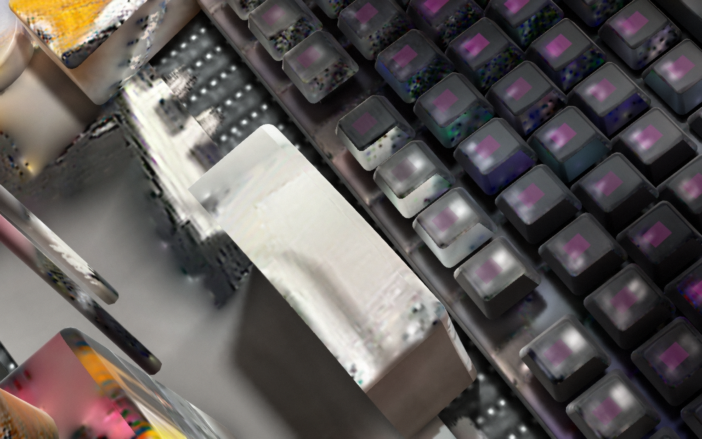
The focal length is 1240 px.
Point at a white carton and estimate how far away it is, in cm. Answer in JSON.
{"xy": [412, 340], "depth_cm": 29.5}
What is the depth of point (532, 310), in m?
0.342
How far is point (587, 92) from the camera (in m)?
0.351
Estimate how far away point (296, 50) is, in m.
0.368
